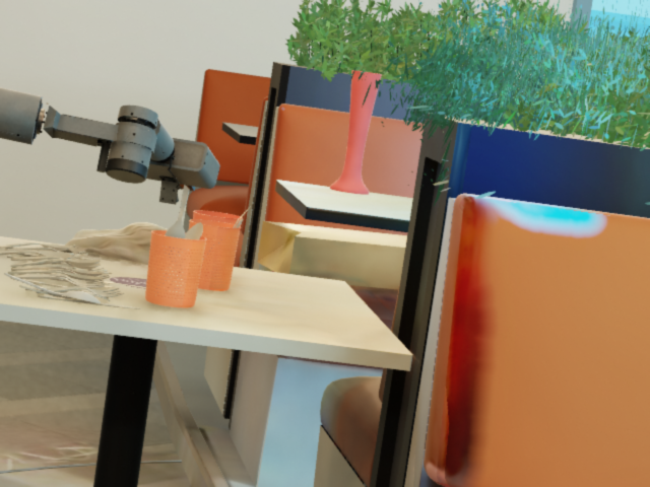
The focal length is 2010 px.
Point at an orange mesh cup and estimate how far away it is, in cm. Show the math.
Position in the image: (180, 299)
Edge pixels: (167, 306), (178, 238)
Size in pixels = √((178 - 167)² + (306 - 238)²) = 69 px
Physical size ≈ 10.9 cm
Depth = focal length · physical size / size in pixels = 2010 · 10.9 / 69 = 317.5 cm
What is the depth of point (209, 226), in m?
3.388
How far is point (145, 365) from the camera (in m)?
3.353
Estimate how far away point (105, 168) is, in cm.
288.1
